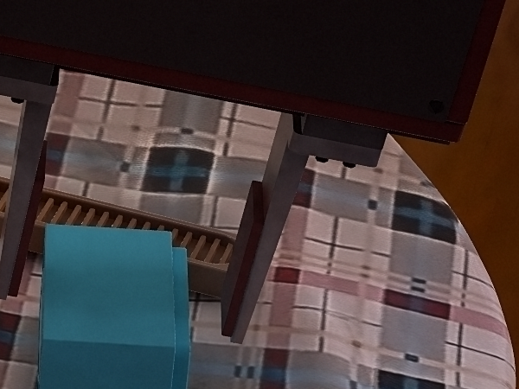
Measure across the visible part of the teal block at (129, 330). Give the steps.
True span ≈ 4.4 cm
Edges: (39, 326), (190, 334)
Span in the image = sqrt((190 - 39)^2 + (334 - 326)^2) = 151 px
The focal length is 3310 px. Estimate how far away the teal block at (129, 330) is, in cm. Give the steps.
Distance from the camera = focal length * true span / span in the image = 3310 * 4.4 / 151 = 96.5 cm
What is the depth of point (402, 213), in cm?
109.9
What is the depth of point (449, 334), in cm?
104.1
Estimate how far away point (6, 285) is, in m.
0.965
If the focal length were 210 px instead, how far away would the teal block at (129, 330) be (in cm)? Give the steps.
Distance from the camera = focal length * true span / span in the image = 210 * 4.4 / 151 = 6.1 cm
